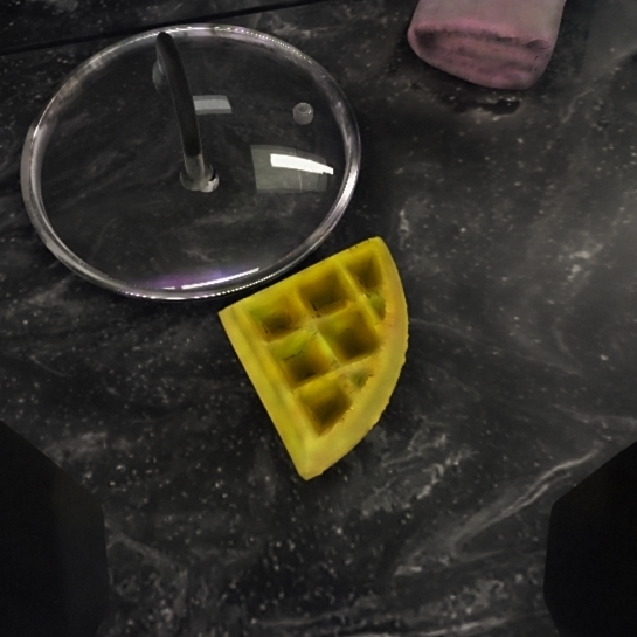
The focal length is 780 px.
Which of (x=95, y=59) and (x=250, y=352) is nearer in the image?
(x=250, y=352)

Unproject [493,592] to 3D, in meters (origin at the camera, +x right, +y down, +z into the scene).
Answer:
(0.069, 0.108, 0.308)

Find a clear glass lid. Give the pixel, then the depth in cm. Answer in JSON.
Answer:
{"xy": [178, 146], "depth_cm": 36.2}

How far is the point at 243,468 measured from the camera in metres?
0.33

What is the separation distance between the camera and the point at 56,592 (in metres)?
0.07

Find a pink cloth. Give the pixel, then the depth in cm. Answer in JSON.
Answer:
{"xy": [489, 39], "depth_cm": 39.6}

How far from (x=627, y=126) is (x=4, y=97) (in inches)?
13.01

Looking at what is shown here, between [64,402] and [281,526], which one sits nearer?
[281,526]

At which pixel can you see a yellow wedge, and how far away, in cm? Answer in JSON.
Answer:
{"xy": [332, 357], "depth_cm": 31.2}

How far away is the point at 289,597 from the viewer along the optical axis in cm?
30.7

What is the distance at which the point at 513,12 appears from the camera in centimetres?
39.2

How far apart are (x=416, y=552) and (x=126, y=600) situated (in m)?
0.12

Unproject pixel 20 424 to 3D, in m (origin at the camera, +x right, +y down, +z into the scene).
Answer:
(-0.130, 0.046, 0.337)

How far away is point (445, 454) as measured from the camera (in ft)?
1.09

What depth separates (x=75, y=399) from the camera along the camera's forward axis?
0.34 m

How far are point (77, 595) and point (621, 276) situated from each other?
340 millimetres

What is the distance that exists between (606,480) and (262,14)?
1.379ft

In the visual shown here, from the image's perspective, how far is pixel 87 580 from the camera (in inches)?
3.00

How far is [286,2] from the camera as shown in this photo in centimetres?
44.3

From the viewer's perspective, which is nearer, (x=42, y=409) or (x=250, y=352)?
(x=250, y=352)
